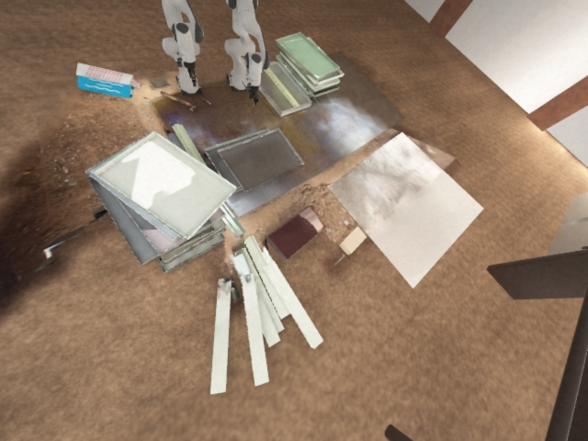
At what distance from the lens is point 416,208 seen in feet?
6.889

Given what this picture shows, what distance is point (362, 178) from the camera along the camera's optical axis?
6.737 ft

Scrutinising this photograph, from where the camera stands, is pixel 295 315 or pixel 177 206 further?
pixel 295 315

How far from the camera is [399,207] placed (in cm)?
204.6

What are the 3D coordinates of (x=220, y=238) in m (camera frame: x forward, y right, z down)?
(1.478, -0.511, 0.125)

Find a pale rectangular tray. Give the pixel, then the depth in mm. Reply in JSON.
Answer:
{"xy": [193, 190], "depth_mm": 1230}

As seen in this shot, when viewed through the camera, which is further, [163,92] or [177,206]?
[163,92]

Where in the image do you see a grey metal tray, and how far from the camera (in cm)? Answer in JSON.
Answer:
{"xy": [261, 159], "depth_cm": 178.4}

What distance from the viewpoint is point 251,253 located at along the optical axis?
1.498 metres

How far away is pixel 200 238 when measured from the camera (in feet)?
4.361

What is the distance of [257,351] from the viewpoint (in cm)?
121.4

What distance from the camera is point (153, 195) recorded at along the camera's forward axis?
1167mm

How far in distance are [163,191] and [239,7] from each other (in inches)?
52.00

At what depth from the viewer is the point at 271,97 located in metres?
2.112

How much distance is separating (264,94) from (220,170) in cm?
102.2

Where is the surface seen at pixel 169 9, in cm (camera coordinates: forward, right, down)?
(146.9, -86.5, -146.5)

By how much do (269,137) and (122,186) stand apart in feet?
3.831

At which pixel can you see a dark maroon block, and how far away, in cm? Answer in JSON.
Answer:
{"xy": [283, 244], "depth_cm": 149.4}

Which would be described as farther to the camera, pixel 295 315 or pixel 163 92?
pixel 163 92

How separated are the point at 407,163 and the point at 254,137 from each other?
5.463ft
